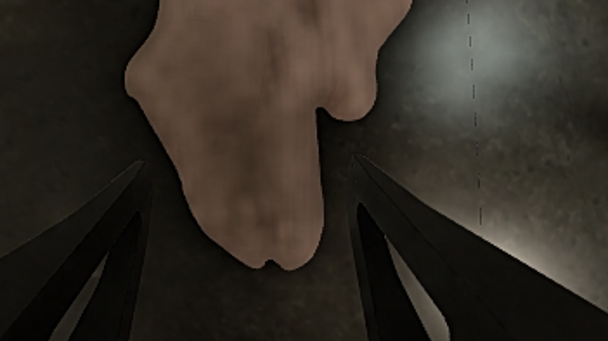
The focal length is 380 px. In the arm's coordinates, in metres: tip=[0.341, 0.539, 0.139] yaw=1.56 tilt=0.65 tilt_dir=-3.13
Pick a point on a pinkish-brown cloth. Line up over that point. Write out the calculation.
Pinkish-brown cloth: at (312, 0)
Spot straight below the gripper: (251, 158)
Offset right in the image ≈ 0.027 m
Offset up in the image ≈ 0.072 m
Image right, in the arm's axes = (cos(yaw), sin(yaw)) = (cos(1.56), sin(1.56)) = (0.011, 1.000)
Image up, in the arm's axes = (-sin(yaw), cos(yaw)) = (-1.000, 0.011)
Move = offset right · image right + offset up · image up = 0.027 · (0.011, 1.000) + 0.072 · (-1.000, 0.011) = (-0.072, 0.028) m
New position = tip + move = (0.341, 0.539) + (-0.072, 0.028) = (0.269, 0.567) m
Length of the move = √((-0.072)² + 0.028²) = 0.077 m
Lined up already (within 0.02 m)? 0.077 ≥ 0.02, so no
